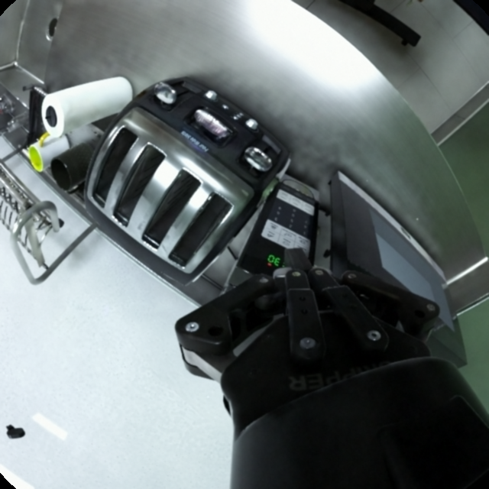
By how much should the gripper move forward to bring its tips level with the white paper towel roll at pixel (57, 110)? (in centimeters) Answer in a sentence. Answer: The forward offset of the white paper towel roll at pixel (57, 110) from the gripper's fingertips along the approach axis is 16.4 cm.
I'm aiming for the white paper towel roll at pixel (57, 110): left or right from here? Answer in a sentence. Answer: Relative to the end effector, the white paper towel roll at pixel (57, 110) falls on the left.
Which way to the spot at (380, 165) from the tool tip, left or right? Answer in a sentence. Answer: To reach the spot at (380, 165), the hand has to go right.
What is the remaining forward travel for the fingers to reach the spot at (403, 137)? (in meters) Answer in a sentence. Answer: The gripper's remaining advance to be level with the spot at (403, 137) is 0.215 m.
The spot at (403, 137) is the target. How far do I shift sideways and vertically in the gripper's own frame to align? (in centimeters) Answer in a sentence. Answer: Aligning the claw with the spot at (403, 137) in the gripper's own frame takes 24.6 cm right and 13.8 cm up.
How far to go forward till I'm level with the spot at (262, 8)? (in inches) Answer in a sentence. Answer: The gripper's remaining advance to be level with the spot at (262, 8) is 8.5 in.
